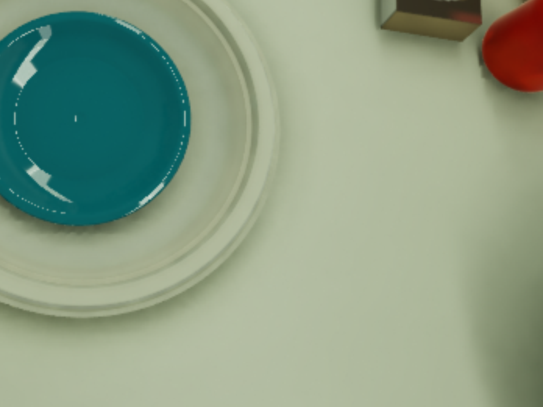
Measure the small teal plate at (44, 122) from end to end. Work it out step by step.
True size ≈ 9.9 cm
Endpoints: (0, 40), (155, 196)
Size in the image = √((155 − 0)² + (196 − 40)²) = 220 px
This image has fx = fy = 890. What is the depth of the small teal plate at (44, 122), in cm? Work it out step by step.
Distance = focal length × true size ÷ size in the image = 890 × 9.9 ÷ 220 = 40.0 cm
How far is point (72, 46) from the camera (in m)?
0.409
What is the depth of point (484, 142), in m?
0.439
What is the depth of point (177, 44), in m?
0.428
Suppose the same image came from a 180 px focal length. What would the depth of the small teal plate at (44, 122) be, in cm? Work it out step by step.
Distance = focal length × true size ÷ size in the image = 180 × 9.9 ÷ 220 = 8.1 cm
